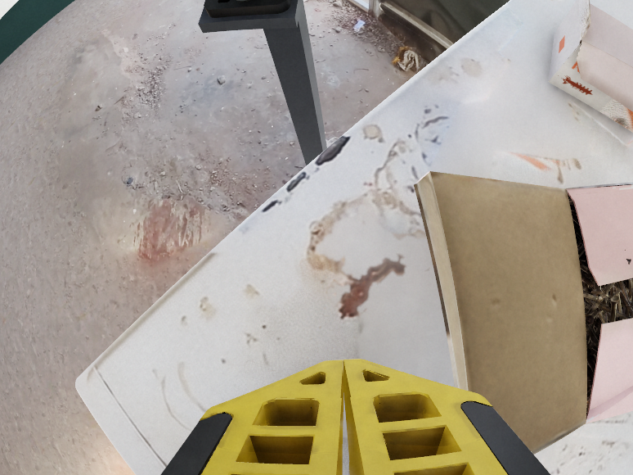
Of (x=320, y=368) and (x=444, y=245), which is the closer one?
(x=320, y=368)

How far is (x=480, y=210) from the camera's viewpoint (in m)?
0.145

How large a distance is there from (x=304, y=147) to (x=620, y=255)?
601mm

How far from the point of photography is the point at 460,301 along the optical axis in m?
0.131

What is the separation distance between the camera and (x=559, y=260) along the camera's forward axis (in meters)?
0.149

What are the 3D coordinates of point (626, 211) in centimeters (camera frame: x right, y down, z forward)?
(17.0, -1.3, 15.5)

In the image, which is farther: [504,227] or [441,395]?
[504,227]

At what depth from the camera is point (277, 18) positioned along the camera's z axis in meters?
0.249

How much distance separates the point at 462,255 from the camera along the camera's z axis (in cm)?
13.7

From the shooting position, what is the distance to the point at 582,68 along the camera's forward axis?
0.190 metres

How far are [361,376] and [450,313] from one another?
0.053 metres

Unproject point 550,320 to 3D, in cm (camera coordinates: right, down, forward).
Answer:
(10.4, 3.7, 14.1)

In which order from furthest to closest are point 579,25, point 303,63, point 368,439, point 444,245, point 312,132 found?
point 312,132, point 303,63, point 579,25, point 444,245, point 368,439

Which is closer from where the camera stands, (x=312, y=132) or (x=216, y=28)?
(x=216, y=28)

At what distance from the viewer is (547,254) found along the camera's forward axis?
14.8 centimetres

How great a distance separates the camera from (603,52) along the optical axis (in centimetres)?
17.8

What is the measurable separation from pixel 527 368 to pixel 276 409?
11.7 cm

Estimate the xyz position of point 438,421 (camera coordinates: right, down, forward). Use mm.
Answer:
(21, 31, 56)

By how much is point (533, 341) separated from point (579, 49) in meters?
0.201

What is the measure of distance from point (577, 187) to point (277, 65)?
0.388 metres

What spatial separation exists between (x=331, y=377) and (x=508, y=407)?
0.095 m

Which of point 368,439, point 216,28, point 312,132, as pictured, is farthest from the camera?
point 312,132

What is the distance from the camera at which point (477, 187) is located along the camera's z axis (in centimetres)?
14.8
